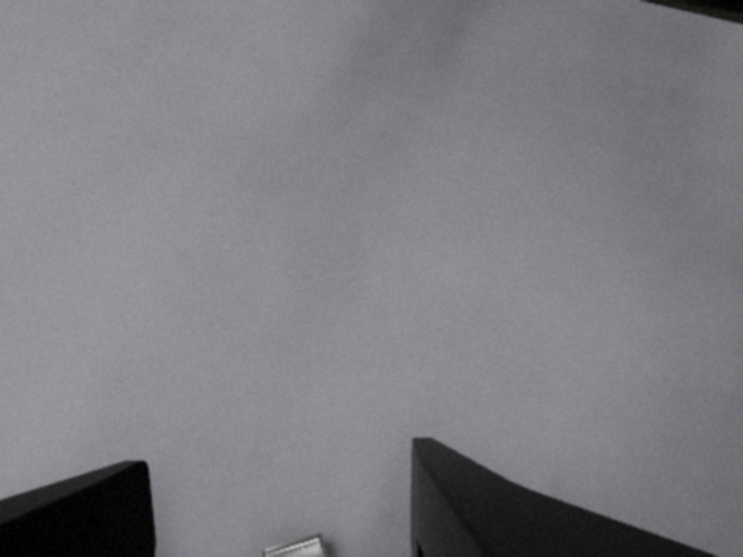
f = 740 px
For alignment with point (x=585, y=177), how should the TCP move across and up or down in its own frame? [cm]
Right: 7.2 centimetres, up: 2.3 centimetres.
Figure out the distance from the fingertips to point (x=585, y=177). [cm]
14.7 centimetres.
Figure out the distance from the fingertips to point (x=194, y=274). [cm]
11.2 centimetres.
